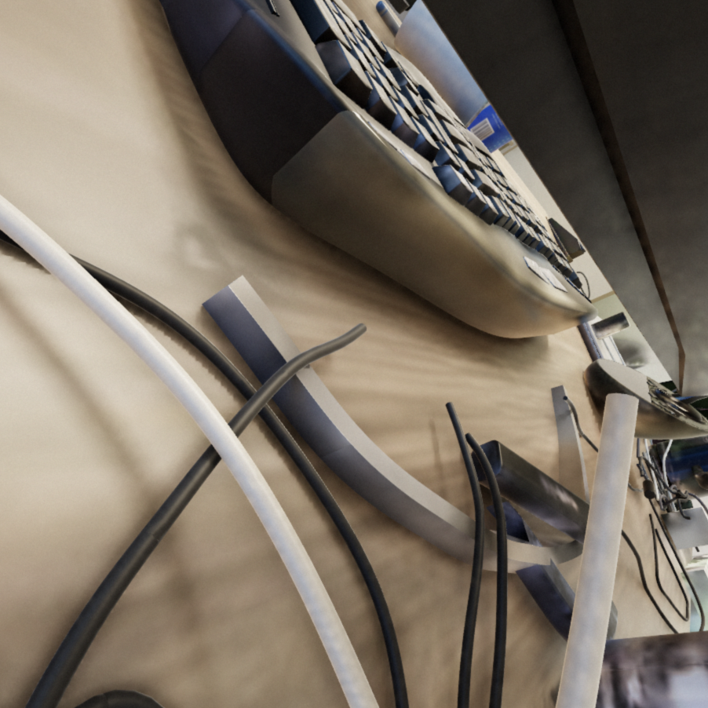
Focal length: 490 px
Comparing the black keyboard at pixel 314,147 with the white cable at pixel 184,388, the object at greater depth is the black keyboard.
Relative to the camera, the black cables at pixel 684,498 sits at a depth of 69 cm.
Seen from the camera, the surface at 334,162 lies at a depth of 17 cm.
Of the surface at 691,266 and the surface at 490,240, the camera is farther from the surface at 490,240.
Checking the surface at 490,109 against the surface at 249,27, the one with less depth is the surface at 249,27.
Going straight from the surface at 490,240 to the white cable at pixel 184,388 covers 18 cm.
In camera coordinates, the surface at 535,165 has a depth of 7 cm.
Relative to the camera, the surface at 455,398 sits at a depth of 26 cm.
